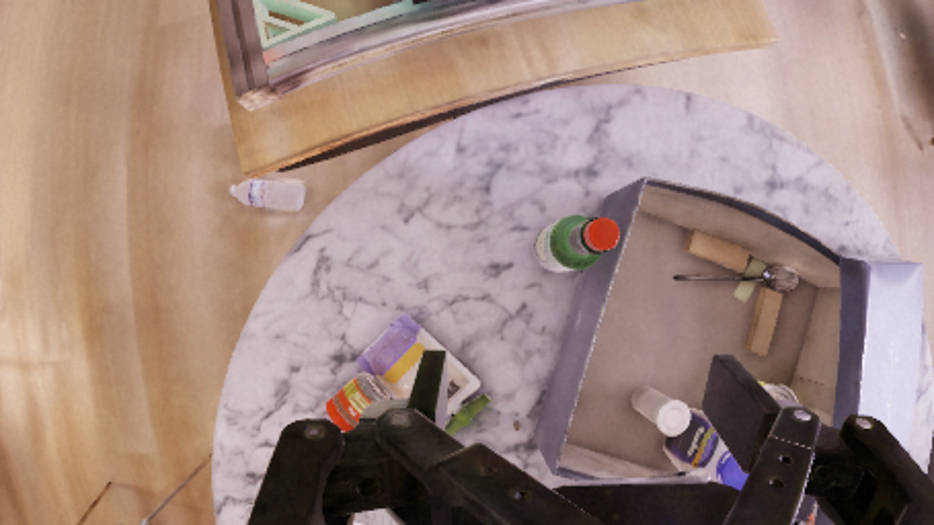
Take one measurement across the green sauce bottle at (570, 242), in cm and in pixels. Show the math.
Actual size: about 4.7 cm
Opposite edges: (570, 215), (570, 270)
Size in pixels = 270 - 215 = 55 px
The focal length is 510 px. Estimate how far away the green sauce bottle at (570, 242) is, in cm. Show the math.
Depth = focal length * actual size / size in pixels = 510 * 4.7 / 55 = 43.6 cm
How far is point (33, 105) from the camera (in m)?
1.131
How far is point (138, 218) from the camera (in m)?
1.199
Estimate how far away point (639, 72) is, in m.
1.236
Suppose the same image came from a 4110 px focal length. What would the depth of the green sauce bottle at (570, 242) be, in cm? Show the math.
Depth = focal length * actual size / size in pixels = 4110 * 4.7 / 55 = 351.2 cm
